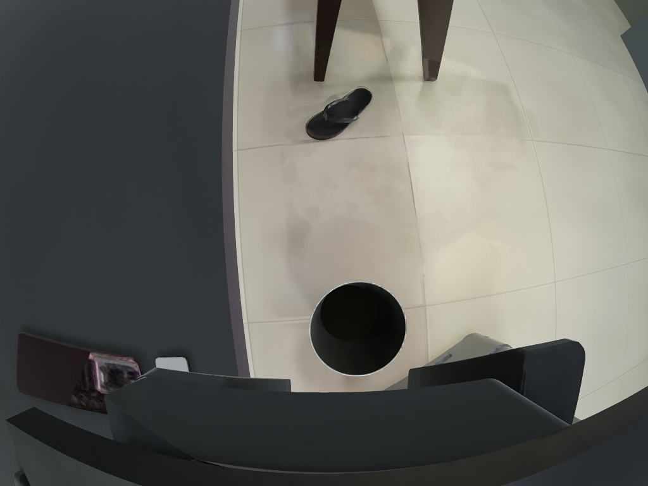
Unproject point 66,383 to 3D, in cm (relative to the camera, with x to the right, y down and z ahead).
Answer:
(-20.8, 11.3, 16.3)

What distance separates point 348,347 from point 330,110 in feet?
2.684

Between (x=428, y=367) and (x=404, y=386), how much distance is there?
886mm

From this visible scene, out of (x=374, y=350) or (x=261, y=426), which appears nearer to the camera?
(x=261, y=426)

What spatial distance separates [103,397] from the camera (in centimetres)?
16.3

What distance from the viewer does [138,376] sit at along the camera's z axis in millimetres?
163

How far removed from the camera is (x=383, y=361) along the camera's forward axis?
2.388 ft

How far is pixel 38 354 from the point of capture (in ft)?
0.538

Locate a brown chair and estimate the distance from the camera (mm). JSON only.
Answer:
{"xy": [430, 20], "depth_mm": 734}

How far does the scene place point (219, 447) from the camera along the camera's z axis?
33mm

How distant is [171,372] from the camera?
0.049 metres

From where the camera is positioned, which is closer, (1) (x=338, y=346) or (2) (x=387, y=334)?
(2) (x=387, y=334)

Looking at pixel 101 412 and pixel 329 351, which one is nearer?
pixel 101 412

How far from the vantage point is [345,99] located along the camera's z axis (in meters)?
1.018

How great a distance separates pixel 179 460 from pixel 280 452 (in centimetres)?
1.4

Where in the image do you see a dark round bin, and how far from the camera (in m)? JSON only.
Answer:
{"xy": [354, 314], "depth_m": 0.981}

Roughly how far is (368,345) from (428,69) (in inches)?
40.01

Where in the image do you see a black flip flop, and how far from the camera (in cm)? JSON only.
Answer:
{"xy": [344, 107], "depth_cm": 102.9}

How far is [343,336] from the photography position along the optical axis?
975mm

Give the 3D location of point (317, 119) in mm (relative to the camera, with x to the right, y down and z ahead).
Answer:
(-22, -441, 1026)
